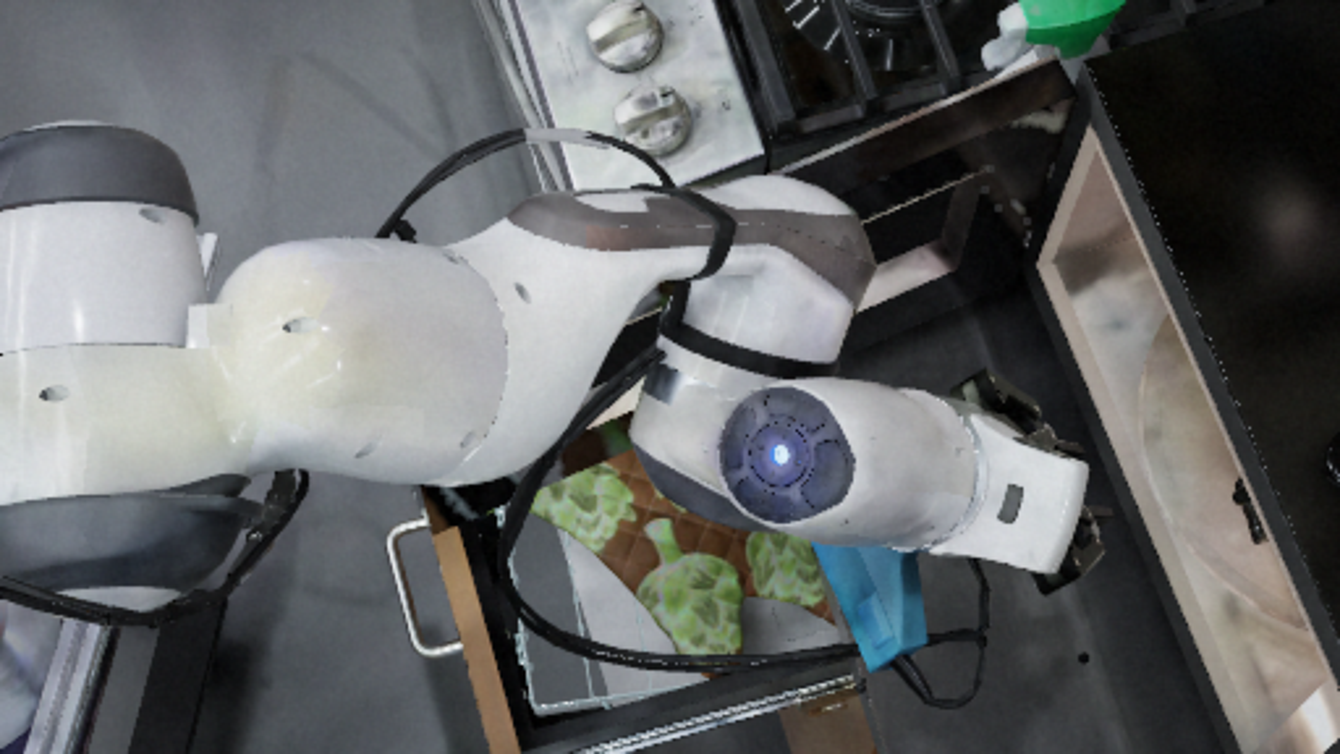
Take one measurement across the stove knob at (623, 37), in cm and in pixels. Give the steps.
Physical span ≈ 5.3 cm
Opposite edges: (599, 62), (651, 10)
Apparent span = √((651 − 599)² + (62 − 10)²) = 74 px
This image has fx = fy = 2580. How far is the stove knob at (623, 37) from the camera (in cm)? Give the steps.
Depth = focal length × physical span / apparent span = 2580 × 5.3 / 74 = 184.8 cm
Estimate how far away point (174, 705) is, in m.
2.50
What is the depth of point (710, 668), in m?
1.53
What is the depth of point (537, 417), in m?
1.19
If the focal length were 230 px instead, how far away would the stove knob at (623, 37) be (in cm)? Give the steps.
Depth = focal length × physical span / apparent span = 230 × 5.3 / 74 = 16.5 cm
